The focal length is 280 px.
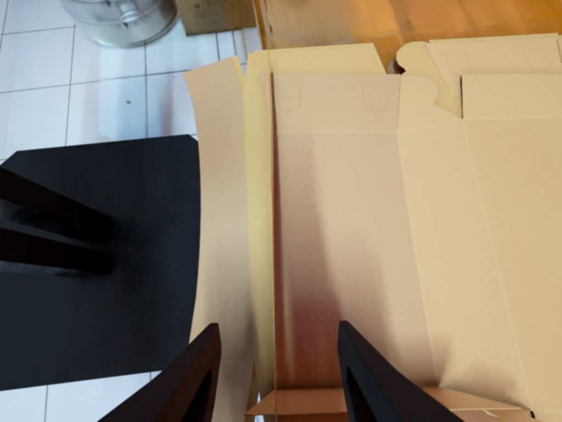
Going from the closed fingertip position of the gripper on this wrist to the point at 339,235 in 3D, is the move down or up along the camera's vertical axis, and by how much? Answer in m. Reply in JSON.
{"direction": "up", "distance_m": 0.031}

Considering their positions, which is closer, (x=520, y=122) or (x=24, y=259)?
(x=520, y=122)

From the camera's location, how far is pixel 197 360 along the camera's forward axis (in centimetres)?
7.9

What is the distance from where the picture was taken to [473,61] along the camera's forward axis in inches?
8.91

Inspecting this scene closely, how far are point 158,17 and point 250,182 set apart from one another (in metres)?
1.337

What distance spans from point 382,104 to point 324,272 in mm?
133

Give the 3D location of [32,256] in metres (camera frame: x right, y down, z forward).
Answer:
(-0.425, 0.078, 0.482)

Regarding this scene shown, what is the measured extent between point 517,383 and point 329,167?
0.167 m

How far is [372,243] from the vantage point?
7.16 inches

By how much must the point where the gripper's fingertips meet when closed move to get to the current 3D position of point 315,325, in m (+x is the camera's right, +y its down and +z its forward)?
(0.021, 0.021, 0.061)

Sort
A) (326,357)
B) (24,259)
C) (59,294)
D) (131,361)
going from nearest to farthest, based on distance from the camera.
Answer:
(326,357), (24,259), (131,361), (59,294)

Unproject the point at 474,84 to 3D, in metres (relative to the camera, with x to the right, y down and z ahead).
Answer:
(0.148, -0.097, 0.216)

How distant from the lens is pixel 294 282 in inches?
6.88

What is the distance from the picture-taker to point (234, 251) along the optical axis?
0.594 ft

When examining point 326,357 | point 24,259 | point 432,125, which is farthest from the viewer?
point 24,259

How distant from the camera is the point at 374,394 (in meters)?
0.068

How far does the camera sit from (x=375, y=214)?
0.614 feet

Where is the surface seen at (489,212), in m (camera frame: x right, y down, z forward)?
(0.139, 0.001, 0.188)

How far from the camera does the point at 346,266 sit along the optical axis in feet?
0.583

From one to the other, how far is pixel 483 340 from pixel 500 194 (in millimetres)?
95

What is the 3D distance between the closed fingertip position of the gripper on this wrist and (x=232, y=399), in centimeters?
8.4

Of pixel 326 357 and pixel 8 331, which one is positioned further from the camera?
pixel 8 331

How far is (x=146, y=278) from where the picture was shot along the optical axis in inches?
27.44

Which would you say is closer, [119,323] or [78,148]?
[119,323]

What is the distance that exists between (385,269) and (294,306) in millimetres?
61

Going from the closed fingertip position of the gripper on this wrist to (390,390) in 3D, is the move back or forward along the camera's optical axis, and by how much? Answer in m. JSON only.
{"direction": "back", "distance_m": 0.043}

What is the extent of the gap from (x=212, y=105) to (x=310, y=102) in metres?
0.074
